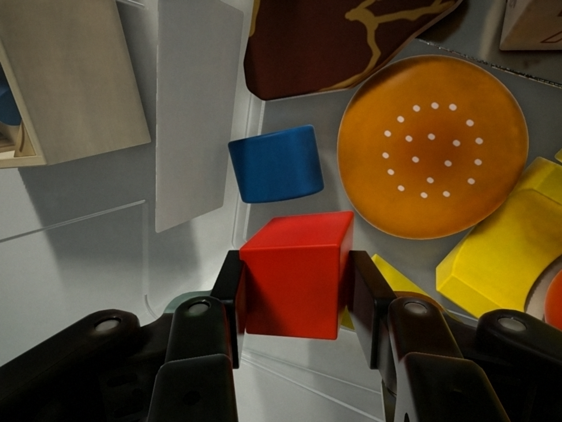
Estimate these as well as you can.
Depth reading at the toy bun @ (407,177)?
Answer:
Around 0.122 meters
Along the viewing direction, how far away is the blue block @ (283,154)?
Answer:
Around 0.129 meters
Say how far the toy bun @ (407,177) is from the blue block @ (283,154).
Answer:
Around 0.049 meters
